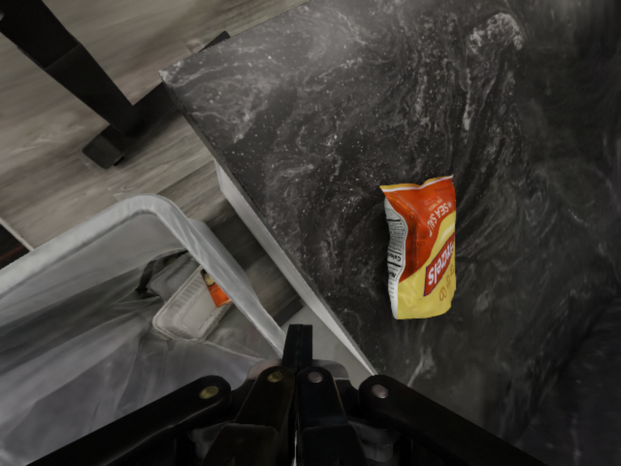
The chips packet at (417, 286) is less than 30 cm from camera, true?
Yes
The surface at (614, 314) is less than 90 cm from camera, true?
Yes
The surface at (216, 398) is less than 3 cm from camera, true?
No
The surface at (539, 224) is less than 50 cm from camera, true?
Yes
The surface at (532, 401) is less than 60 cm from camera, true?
Yes
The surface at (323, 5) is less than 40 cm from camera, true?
Yes
